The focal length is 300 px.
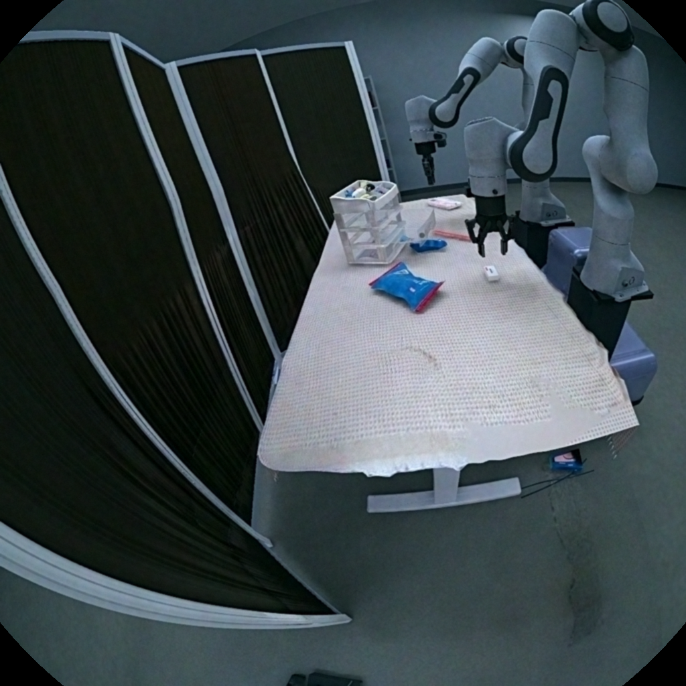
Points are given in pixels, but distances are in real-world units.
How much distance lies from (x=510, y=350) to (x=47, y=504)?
76.0 cm

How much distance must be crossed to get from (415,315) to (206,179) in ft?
3.379

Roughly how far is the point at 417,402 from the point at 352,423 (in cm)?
12.5

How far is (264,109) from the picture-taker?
44.51 inches

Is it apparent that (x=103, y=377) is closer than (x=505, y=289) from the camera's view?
Yes

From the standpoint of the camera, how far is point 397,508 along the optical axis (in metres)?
1.019

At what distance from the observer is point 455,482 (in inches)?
33.46

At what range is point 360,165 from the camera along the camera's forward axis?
1.629 metres

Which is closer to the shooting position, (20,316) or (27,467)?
(27,467)

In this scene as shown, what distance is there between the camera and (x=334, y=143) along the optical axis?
148.0 centimetres

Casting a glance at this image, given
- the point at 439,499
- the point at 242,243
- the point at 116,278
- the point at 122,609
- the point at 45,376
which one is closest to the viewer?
the point at 122,609

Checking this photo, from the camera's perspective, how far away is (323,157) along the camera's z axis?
1.480m

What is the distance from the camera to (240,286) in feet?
4.486

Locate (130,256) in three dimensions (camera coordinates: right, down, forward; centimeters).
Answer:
(-49.0, -19.9, 56.7)

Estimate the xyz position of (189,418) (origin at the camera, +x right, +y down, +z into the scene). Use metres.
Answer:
(-0.432, 0.212, 0.766)

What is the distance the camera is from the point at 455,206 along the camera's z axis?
1221 mm

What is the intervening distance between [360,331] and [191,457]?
57.5cm

